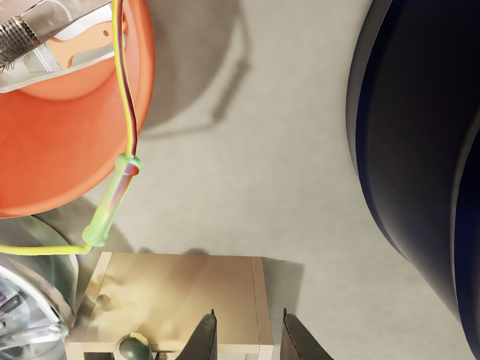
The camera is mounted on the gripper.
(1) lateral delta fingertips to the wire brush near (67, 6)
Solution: left: 0.163 m
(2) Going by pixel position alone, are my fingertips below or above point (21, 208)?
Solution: below
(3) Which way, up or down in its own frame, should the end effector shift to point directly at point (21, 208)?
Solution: down
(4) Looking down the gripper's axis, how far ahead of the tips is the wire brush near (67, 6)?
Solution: around 0.339 m
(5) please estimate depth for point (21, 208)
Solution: around 0.391 m
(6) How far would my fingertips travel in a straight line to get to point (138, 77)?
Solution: around 0.244 m
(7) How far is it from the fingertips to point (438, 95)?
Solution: around 0.273 m
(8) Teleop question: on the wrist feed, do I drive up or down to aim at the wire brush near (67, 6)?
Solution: up
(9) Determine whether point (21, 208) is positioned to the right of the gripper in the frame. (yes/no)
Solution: no
